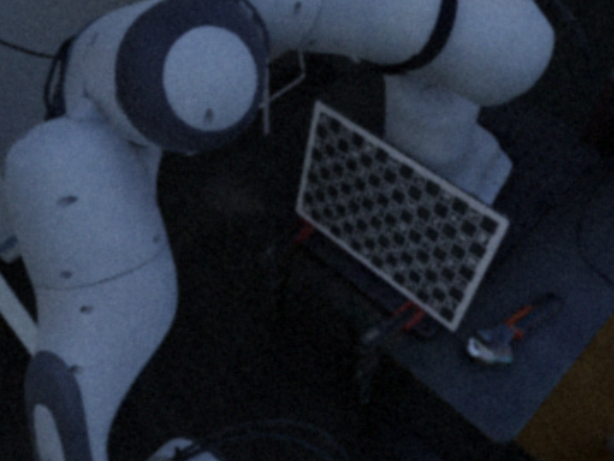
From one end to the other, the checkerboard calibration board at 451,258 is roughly twenty-nine centimetres.
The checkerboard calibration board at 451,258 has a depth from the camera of seventy-seven centimetres.
